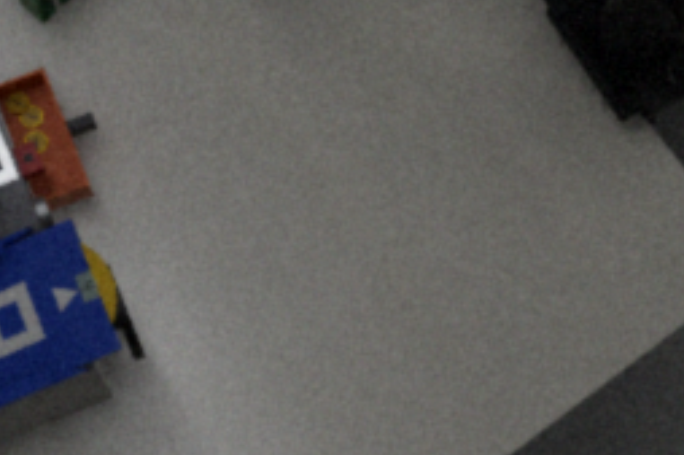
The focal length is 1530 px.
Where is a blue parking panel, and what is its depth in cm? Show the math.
Location: (4, 316)
Edge pixels: (2, 255), (47, 368)
Apparent span = sqrt((47 - 2)**2 + (368 - 255)**2) = 122 px
Real span ~ 9.3 cm
Depth = focal length * real span / apparent span = 1530 * 9.3 / 122 = 116.6 cm
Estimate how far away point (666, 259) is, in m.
1.320
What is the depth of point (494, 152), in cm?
133.3
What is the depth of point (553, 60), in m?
1.351
